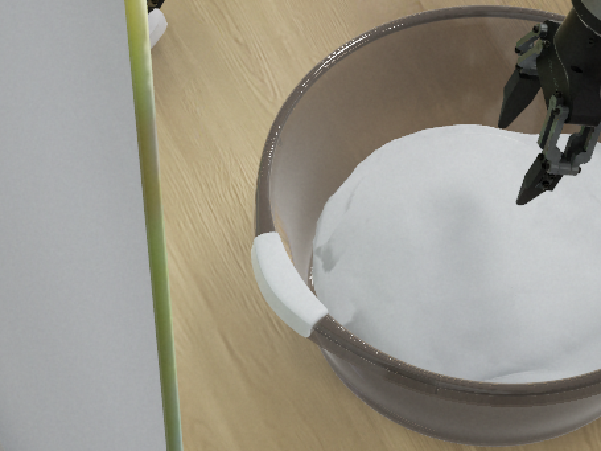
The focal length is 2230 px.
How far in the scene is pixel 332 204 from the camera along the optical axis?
1.82m

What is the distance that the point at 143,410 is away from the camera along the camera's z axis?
114.6cm

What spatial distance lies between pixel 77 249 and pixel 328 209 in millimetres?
714

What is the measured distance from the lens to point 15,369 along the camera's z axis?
4.774ft

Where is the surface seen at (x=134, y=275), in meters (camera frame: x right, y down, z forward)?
(-0.077, 0.023, 1.036)

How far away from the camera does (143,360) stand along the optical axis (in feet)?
3.59

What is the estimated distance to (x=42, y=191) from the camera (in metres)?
1.14

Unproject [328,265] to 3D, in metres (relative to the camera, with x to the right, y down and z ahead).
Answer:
(0.022, 0.031, 1.772)

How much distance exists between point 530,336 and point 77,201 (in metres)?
0.71

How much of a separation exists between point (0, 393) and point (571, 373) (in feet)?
1.49

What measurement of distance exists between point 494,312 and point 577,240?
9.8 centimetres

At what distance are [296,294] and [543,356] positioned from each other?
21.0 centimetres

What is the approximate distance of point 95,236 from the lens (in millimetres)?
1072

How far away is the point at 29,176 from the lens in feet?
3.78

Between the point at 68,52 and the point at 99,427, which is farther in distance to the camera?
the point at 99,427

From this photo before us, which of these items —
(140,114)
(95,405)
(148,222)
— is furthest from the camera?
(95,405)

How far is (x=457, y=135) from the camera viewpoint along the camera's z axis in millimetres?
1852

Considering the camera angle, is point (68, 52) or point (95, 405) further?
point (95, 405)

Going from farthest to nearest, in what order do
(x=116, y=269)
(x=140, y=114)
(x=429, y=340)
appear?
(x=429, y=340) → (x=116, y=269) → (x=140, y=114)

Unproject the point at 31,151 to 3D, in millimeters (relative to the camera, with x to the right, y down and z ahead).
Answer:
(-136, -37, 1123)

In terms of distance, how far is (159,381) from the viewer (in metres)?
1.08

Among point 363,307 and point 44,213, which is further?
point 363,307

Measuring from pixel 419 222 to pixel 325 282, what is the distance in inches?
3.50
